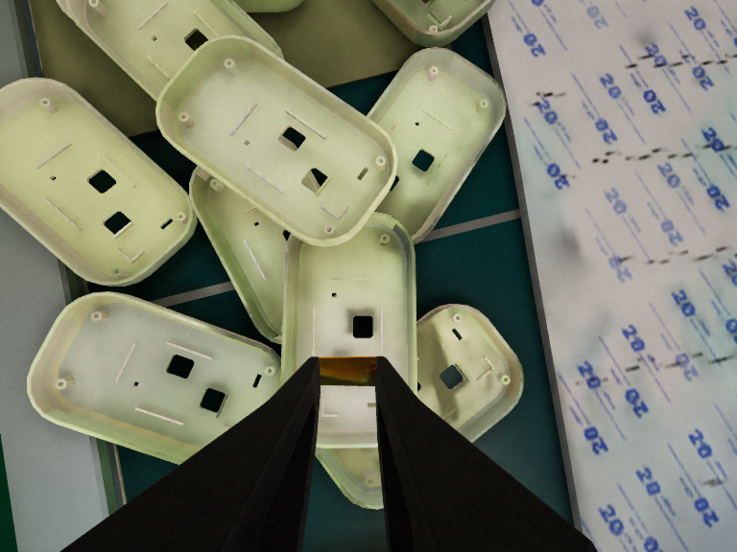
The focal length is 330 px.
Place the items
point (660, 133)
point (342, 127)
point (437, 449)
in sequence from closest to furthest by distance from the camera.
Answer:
point (437, 449), point (342, 127), point (660, 133)

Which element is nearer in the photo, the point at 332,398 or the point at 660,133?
the point at 332,398

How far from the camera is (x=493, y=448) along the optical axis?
156 millimetres

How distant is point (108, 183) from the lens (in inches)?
6.33

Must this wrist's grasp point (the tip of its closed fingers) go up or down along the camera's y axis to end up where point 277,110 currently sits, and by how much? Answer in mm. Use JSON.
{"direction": "up", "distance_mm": 105}

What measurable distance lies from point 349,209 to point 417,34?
96 millimetres

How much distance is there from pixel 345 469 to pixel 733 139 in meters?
0.25

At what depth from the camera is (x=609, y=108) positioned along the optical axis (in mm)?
165

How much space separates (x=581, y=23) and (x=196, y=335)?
0.808 feet

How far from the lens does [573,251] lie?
0.16m

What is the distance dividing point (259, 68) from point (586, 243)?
172 mm

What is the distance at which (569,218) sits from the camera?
0.16 metres

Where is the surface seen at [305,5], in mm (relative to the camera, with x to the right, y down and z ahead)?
(-33, -140, 169)

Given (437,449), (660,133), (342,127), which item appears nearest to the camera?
(437,449)

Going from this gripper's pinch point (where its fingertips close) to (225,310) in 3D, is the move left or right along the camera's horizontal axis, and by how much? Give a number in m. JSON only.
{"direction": "left", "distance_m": 0.062}

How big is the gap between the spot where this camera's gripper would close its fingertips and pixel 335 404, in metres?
0.04

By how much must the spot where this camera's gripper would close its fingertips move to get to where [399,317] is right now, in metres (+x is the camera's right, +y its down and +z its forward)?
(0.021, -0.014, 0.034)

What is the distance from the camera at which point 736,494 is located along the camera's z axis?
15.1cm

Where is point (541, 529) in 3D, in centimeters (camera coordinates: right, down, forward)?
(2.2, 3.2, 4.1)

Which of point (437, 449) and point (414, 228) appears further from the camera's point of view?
point (414, 228)

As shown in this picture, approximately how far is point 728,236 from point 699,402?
8.2 centimetres

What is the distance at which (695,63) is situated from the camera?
168mm

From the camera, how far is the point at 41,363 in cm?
13.4

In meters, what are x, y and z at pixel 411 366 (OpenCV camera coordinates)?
(0.018, 0.039, 0.140)

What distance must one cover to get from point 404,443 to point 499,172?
150 millimetres

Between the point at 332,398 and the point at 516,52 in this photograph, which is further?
the point at 516,52

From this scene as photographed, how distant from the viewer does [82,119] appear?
6.07 inches
